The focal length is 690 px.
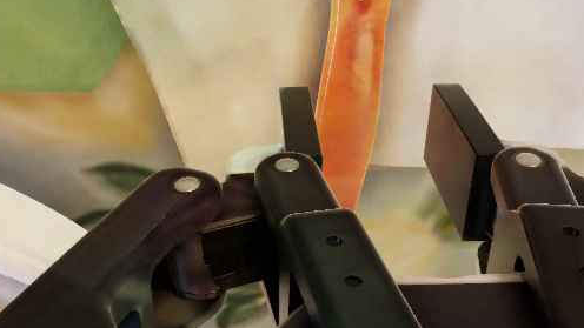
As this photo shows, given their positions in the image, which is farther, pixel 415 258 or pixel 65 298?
pixel 415 258

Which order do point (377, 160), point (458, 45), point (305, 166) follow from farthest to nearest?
point (377, 160) > point (458, 45) > point (305, 166)

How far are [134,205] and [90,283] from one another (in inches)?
0.83

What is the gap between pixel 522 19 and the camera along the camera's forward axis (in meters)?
0.18

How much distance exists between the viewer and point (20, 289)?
232 millimetres

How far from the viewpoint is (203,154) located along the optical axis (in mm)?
202

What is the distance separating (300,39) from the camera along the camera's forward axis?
18.2cm

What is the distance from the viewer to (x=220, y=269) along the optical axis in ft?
0.41

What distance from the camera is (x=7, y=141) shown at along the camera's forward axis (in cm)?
21.2

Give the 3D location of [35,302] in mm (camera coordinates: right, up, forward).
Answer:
(-35, -19, 92)

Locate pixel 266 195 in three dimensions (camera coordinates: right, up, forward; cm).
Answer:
(-0.4, -0.5, 11.8)

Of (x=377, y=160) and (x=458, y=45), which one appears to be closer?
(x=458, y=45)

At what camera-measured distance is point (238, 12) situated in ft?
0.55

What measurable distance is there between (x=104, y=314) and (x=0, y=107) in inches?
5.25

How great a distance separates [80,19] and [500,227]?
4.72 inches

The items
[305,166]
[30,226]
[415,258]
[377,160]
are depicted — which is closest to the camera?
[305,166]

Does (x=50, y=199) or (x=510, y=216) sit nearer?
(x=510, y=216)

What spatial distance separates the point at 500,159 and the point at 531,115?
81 mm

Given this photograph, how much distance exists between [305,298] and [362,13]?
9.5 cm

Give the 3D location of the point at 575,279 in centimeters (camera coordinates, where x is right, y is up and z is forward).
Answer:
(3.7, -1.5, 9.2)

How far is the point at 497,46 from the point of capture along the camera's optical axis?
186 millimetres

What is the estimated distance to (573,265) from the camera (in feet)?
0.31

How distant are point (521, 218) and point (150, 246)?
57 millimetres
